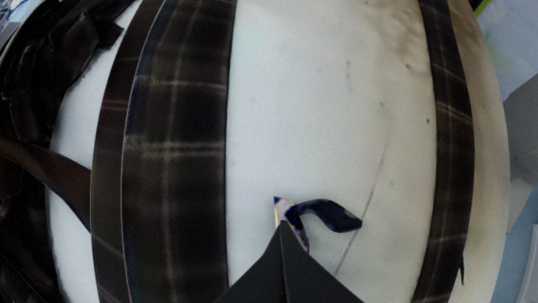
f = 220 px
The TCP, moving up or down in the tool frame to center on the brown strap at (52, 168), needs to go 18 mm up.
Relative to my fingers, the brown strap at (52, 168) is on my left.
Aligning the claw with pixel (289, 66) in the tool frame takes 5 mm right and 79 mm up.
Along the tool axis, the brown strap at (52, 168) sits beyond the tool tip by 12 mm.
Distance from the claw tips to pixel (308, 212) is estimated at 24 mm.
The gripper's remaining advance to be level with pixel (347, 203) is 25 mm.
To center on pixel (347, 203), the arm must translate right.
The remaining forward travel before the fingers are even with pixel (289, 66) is 88 mm.
